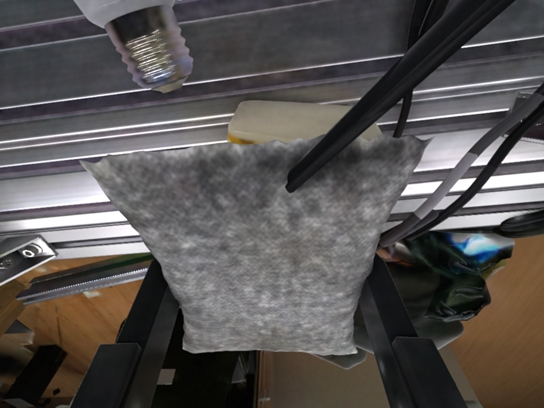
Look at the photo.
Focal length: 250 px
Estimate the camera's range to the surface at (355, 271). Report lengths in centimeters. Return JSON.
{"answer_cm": 8.7}
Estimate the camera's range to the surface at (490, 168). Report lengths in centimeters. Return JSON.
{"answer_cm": 15.9}
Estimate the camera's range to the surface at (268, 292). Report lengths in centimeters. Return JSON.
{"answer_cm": 9.2}
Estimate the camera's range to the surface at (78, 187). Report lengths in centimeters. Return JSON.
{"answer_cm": 20.3}
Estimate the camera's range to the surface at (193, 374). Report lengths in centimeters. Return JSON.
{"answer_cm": 83.2}
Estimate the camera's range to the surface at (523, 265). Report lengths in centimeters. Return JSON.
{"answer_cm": 134.2}
